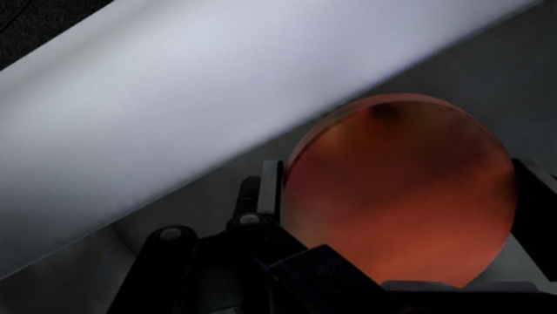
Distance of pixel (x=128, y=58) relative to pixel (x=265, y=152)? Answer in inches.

6 in

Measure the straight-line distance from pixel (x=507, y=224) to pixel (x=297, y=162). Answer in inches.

3 in

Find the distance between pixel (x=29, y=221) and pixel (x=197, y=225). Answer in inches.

6 in

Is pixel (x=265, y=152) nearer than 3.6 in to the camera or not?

Nope

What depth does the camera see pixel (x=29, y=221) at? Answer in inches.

2 in

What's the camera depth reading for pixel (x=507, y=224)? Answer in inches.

6 in

